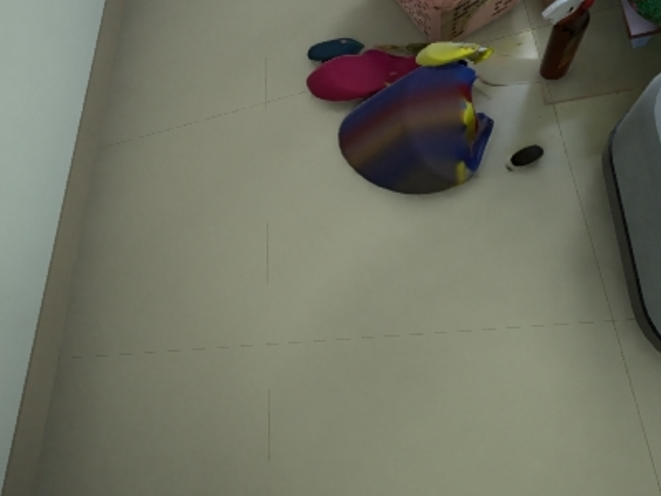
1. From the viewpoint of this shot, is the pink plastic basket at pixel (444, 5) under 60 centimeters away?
nope
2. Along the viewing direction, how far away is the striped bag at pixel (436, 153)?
about 99.6 centimeters
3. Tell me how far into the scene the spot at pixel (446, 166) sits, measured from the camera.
about 99.9 centimeters
